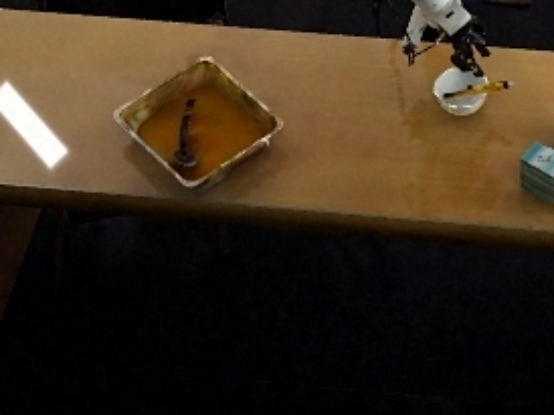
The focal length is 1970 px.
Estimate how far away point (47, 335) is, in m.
5.199
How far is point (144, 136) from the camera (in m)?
4.583
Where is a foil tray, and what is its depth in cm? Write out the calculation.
Location: (239, 132)
Endpoints: (159, 161), (236, 80)
Apparent size = √((236 − 159)² + (161 − 80)²) = 112 px
Actual size ≈ 26.2 cm
Depth = focal length × actual size / apparent size = 1970 × 26.2 / 112 = 460.8 cm
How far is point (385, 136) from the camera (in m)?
4.574
